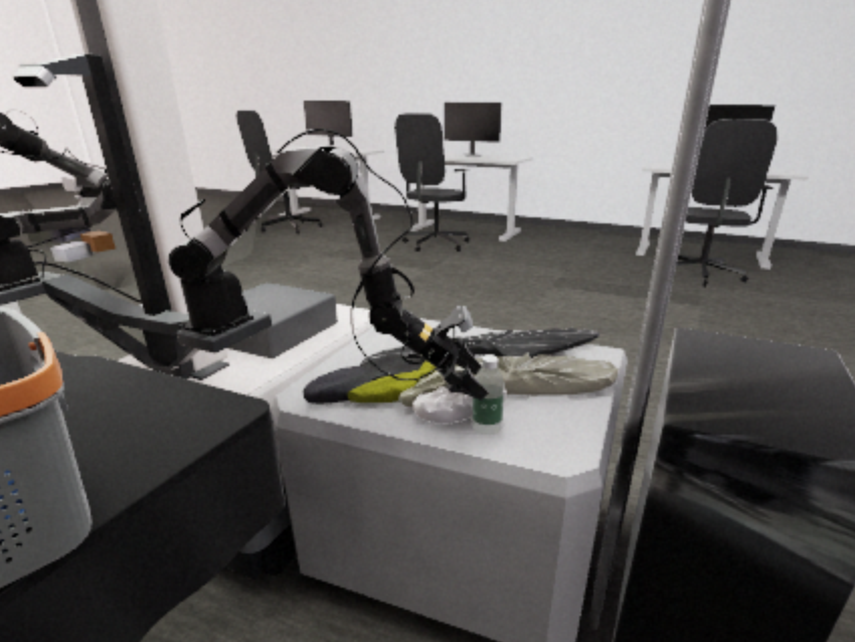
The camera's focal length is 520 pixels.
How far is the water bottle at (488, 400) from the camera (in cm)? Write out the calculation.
True size ≈ 16.4 cm
Opposite edges: (488, 354), (488, 434)
Apparent size = 434 − 354 = 80 px
Distance from the camera = focal length × true size ÷ apparent size = 520 × 16.4 ÷ 80 = 106.6 cm
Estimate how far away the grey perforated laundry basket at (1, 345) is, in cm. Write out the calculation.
True size ≈ 27.6 cm
Opposite edges: (17, 311), (17, 579)
Apparent size = 579 − 311 = 268 px
Distance from the camera = focal length × true size ÷ apparent size = 520 × 27.6 ÷ 268 = 53.6 cm
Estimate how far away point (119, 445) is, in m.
0.682
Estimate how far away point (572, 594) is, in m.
1.077
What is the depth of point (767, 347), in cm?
119.5
